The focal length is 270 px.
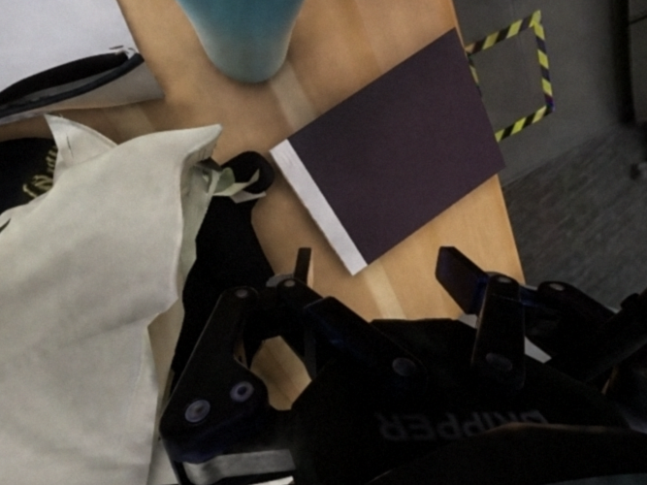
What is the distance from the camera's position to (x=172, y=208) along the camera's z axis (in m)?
0.107

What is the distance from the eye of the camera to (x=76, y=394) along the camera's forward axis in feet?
0.343

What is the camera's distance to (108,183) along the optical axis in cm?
11.0

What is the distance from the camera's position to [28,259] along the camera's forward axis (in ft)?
0.349

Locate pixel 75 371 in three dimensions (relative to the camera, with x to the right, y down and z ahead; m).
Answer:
(-0.092, 0.048, 0.102)

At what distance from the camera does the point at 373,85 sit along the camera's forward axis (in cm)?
24.6

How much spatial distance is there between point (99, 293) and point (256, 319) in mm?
58

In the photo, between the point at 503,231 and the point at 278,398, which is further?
the point at 503,231

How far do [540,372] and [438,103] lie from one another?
26.1 centimetres

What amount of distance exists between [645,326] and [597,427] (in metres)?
0.047

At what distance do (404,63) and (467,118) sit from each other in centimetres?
8.6

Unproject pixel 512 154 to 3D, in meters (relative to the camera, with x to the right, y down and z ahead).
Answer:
(1.059, -0.489, 1.491)

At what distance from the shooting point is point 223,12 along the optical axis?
126 mm

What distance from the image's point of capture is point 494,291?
4.19 inches

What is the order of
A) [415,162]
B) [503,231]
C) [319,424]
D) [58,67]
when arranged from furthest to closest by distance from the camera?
1. [503,231]
2. [415,162]
3. [58,67]
4. [319,424]

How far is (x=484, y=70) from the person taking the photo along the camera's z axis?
1338 mm

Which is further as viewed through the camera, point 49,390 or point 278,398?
point 278,398
